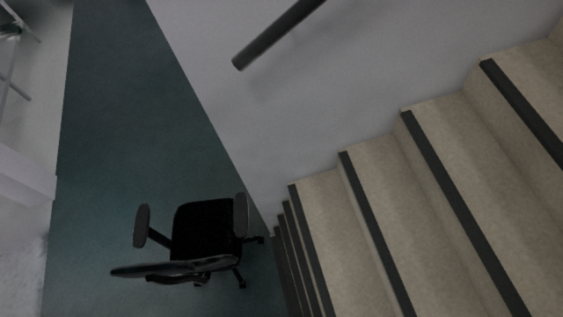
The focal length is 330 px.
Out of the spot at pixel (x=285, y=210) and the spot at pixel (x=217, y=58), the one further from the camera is the spot at pixel (x=285, y=210).
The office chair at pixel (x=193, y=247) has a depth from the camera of 6.3 ft.
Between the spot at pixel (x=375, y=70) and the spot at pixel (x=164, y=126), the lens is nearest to the spot at pixel (x=375, y=70).
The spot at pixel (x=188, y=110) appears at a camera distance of 10.0 ft.
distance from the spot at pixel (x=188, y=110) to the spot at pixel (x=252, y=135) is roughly 6.7 ft
